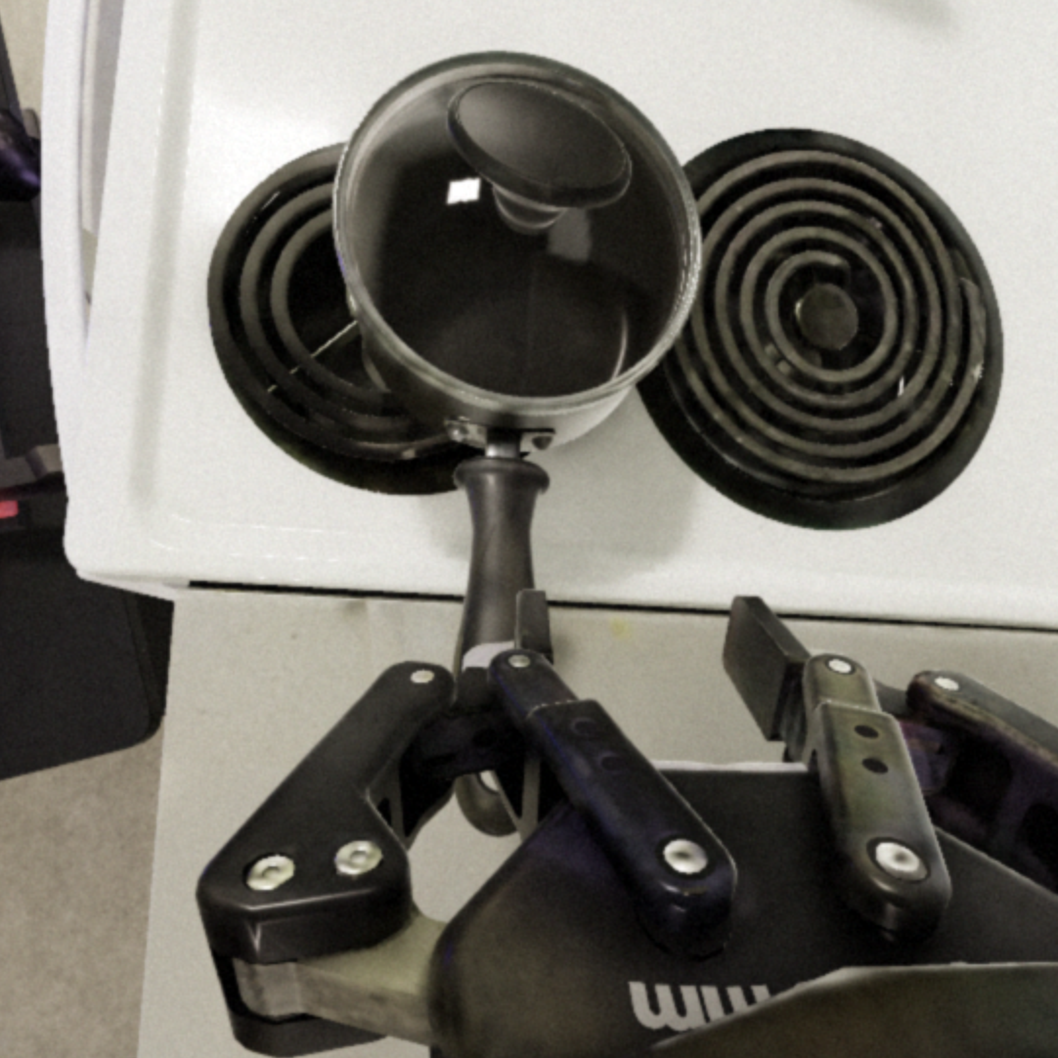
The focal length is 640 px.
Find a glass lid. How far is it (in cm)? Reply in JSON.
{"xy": [554, 227], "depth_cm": 24.2}
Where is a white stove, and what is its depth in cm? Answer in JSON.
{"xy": [71, 327], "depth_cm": 35.2}
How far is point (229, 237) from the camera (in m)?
0.30
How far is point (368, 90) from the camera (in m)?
0.34
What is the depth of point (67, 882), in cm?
109.3
